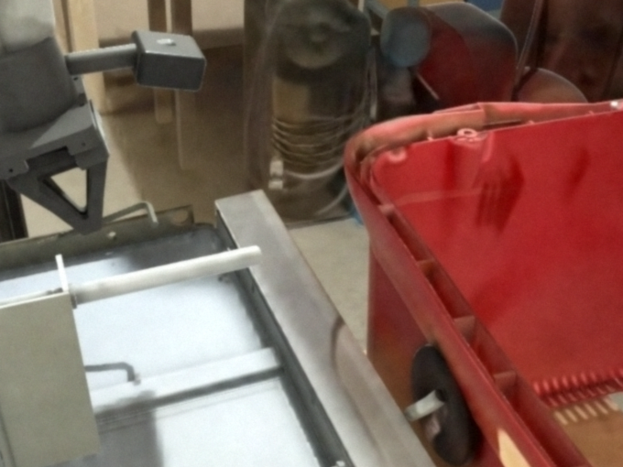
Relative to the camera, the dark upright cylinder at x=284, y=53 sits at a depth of 1.996 m.
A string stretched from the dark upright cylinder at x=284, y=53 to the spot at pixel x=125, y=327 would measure 1.503 m.
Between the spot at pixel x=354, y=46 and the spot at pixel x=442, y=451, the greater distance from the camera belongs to the spot at pixel x=354, y=46.
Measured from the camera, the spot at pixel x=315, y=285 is 0.590 m away.
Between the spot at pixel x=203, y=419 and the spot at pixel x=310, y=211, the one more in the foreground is the spot at pixel x=203, y=419.
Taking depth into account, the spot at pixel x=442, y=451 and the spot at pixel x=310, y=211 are 1.823 m apart.
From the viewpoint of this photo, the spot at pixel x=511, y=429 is 0.383 m away.
